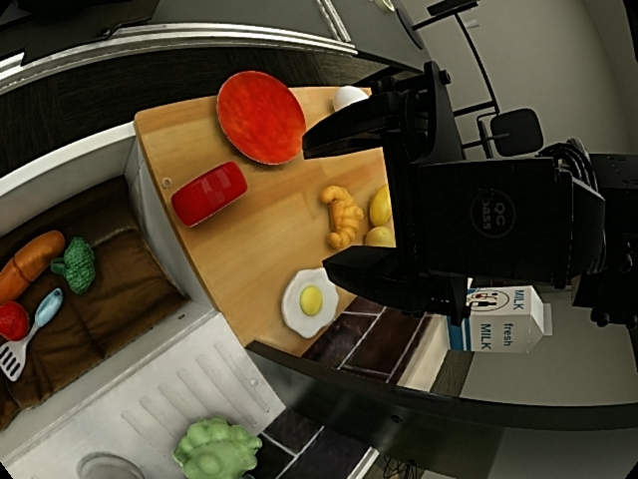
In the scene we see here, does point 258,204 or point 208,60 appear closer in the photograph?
point 258,204

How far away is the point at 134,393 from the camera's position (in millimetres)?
125

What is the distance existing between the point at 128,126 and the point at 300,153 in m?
0.161

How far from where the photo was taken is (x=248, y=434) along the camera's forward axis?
149mm

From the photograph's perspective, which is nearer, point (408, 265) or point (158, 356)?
point (408, 265)

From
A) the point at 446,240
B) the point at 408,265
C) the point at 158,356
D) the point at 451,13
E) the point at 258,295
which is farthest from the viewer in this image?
the point at 451,13

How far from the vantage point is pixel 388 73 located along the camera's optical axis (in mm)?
1007

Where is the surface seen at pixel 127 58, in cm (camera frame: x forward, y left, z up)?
(53.9, 59.2, 55.8)

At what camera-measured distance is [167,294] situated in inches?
8.78

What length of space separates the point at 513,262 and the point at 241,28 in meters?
0.327

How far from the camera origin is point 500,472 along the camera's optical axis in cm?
7.6

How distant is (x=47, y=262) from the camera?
0.148 metres

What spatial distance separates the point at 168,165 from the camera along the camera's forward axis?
0.532ft

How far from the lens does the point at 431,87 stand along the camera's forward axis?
7.3cm

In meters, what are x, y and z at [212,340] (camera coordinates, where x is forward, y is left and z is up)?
(0.173, 0.077, -0.073)

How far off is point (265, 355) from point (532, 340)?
205 mm

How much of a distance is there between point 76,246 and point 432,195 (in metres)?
0.259
